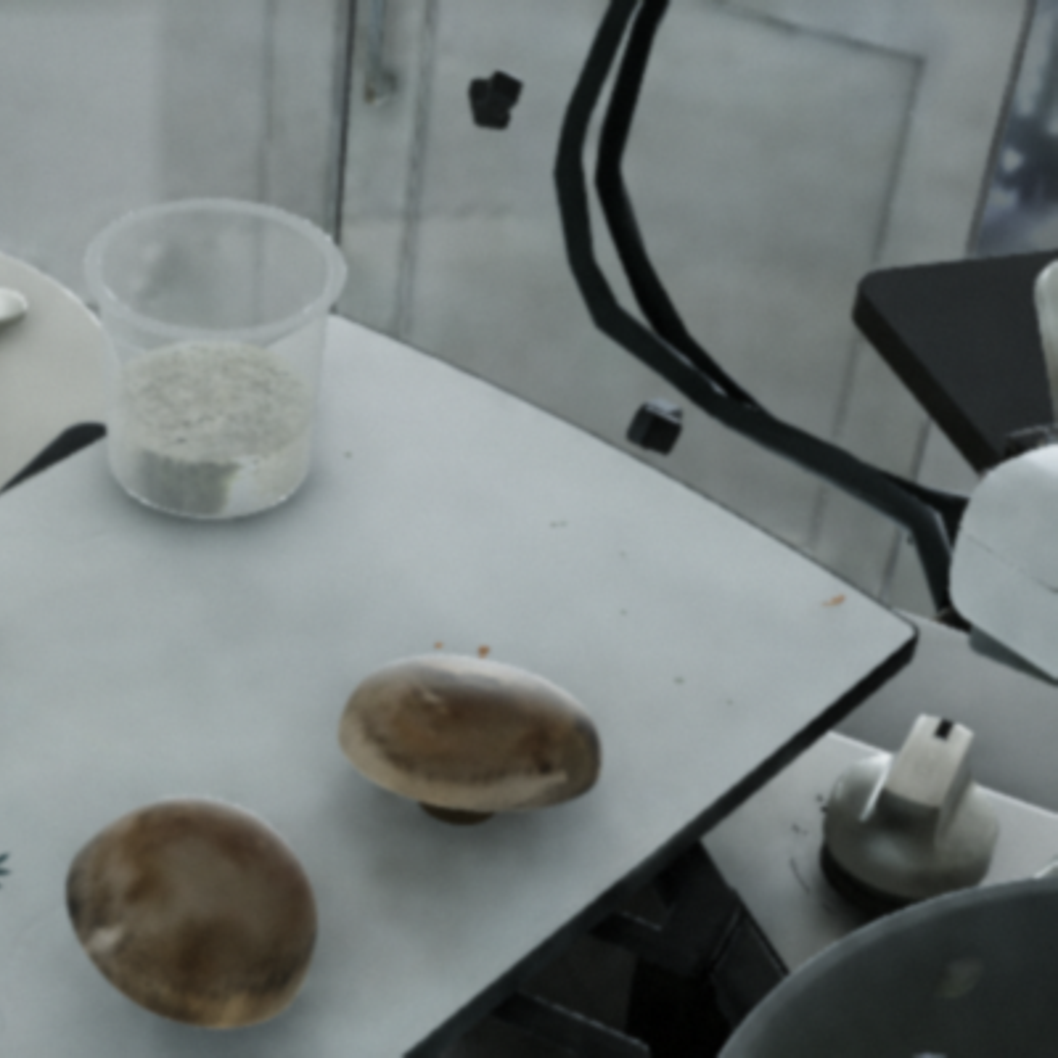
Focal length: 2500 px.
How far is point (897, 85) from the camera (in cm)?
173.9
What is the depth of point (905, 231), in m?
1.79
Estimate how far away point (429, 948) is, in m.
0.57
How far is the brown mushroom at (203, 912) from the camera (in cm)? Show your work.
True span ≈ 5.3 cm
Edges: (68, 912), (316, 912)
Apparent span = 316 - 68 = 248 px
Depth = focal length * true span / apparent span = 2500 * 5.3 / 248 = 53.4 cm
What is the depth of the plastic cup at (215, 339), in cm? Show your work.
True span ≈ 9.1 cm
Edges: (215, 199), (215, 517)
Apparent span = 517 - 199 = 318 px
Depth = focal length * true span / apparent span = 2500 * 9.1 / 318 = 71.5 cm
